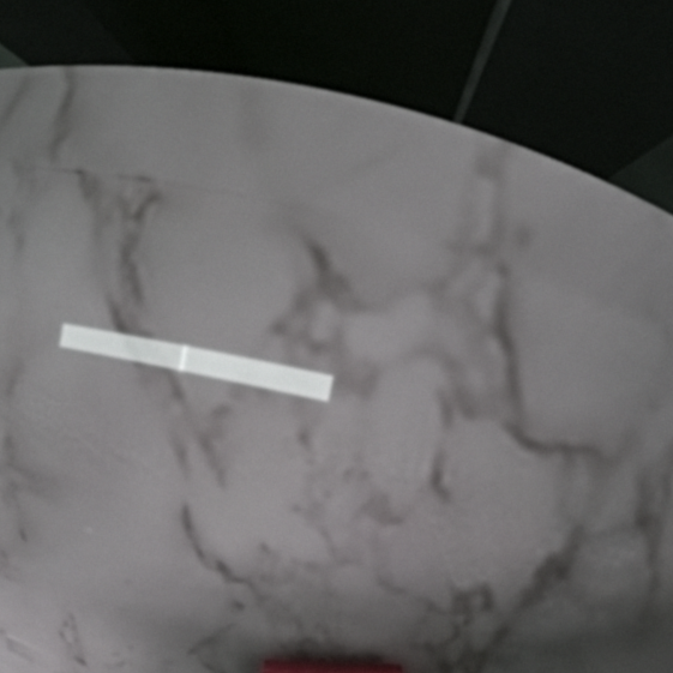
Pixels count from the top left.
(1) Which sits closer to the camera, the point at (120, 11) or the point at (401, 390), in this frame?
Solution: point at (401, 390)
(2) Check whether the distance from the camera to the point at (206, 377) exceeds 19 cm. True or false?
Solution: False.
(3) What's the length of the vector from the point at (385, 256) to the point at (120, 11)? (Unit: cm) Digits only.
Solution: 41.0
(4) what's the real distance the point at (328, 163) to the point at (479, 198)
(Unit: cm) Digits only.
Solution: 4.2
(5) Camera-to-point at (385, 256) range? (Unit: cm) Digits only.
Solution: 13.3
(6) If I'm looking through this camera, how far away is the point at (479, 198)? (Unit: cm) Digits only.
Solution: 13.1
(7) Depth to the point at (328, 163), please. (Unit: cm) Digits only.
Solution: 13.5
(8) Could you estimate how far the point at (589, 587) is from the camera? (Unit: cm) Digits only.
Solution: 12.5
